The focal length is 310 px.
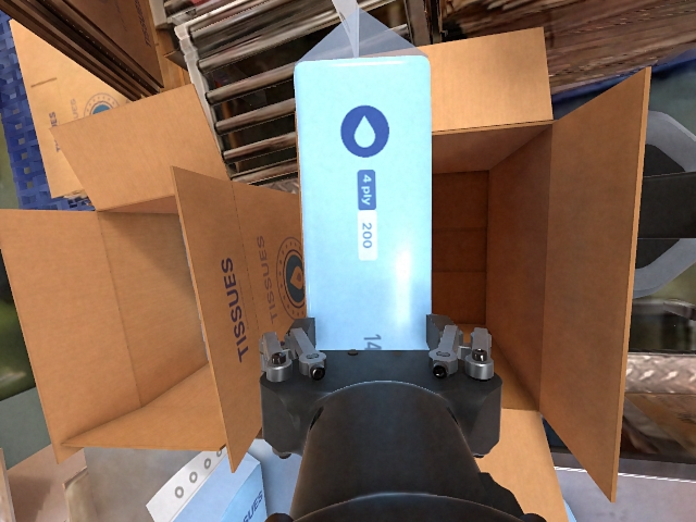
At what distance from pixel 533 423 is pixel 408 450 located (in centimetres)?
41.8

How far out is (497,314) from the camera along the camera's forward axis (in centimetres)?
59.9

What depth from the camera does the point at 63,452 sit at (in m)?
0.426

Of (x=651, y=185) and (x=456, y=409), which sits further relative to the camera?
(x=651, y=185)

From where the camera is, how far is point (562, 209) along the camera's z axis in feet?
1.077

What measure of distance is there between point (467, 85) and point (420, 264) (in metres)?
0.302

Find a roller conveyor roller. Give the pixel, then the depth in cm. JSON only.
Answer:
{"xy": [308, 25], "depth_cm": 70.9}

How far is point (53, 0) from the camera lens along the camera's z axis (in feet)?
1.903

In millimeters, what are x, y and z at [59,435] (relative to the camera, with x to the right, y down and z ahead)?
(-399, 241, 423)

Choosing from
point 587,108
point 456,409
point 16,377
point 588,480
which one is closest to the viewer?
point 456,409

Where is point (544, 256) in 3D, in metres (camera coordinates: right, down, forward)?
(0.237, -0.006, 0.371)

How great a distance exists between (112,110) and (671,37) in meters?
1.101

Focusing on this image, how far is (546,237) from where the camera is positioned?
1.195 ft

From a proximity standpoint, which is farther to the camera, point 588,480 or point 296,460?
point 296,460

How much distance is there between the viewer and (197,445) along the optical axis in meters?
0.375

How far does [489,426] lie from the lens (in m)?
0.109

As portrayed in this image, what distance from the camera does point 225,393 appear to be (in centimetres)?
35.8

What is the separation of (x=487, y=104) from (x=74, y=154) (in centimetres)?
59.5
